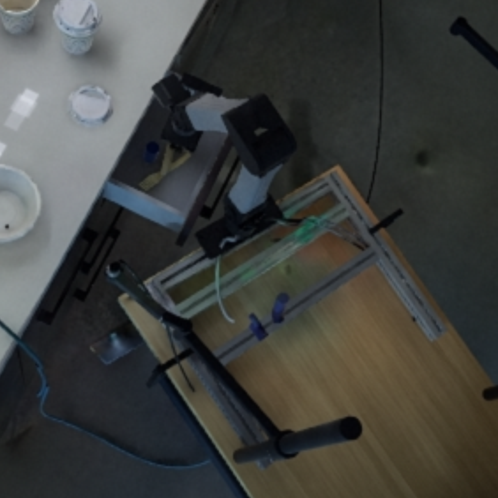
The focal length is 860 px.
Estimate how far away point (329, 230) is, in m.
1.993
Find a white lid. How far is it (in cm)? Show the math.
Location: (73, 18)
Edge pixels: (62, 0), (93, 31)
Size in the image = sqrt((93 - 62)**2 + (31 - 0)**2) = 44 px
True size ~ 8.4 cm
Depth = focal length * true size / size in the image = 860 * 8.4 / 44 = 164.2 cm
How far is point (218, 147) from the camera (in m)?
1.951
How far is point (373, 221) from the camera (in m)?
2.078
